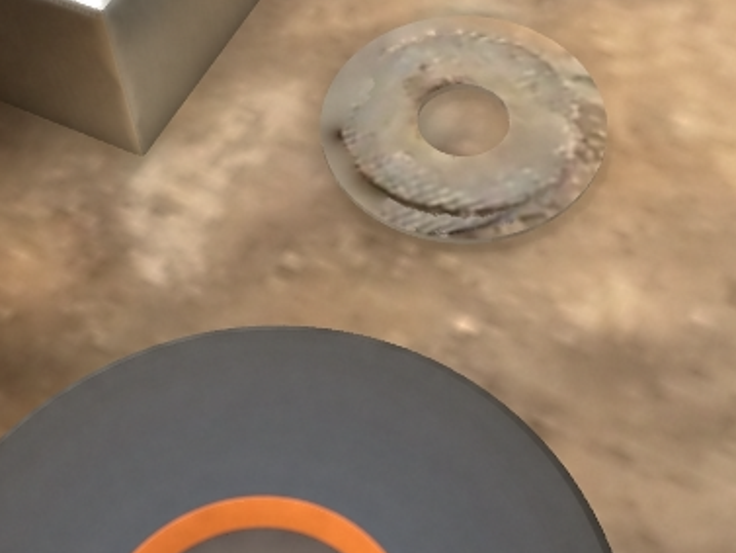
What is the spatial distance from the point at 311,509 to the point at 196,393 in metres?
0.03

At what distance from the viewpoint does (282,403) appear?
8.55 inches

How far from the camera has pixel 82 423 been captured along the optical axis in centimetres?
21.7

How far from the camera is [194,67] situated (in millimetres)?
377

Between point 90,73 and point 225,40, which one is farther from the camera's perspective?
point 225,40

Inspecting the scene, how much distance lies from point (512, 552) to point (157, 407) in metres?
0.06

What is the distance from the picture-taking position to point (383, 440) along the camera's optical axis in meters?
0.21

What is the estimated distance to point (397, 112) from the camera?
0.37m

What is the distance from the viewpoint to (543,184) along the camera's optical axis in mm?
357

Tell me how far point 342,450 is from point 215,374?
0.02 meters

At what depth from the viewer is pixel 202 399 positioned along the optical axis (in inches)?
8.59

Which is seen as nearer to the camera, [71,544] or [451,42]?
[71,544]

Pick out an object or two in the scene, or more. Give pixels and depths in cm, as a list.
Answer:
- grey worn disc (574, 120): 36.8 cm

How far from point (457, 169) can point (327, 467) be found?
0.534ft

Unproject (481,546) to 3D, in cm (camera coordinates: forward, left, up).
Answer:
(20.3, -1.7, -3.9)

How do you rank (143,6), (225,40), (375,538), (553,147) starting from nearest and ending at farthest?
(375,538), (143,6), (553,147), (225,40)

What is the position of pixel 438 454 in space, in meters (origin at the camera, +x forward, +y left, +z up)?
(0.211, -0.011, -0.027)

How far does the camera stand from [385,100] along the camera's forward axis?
374mm
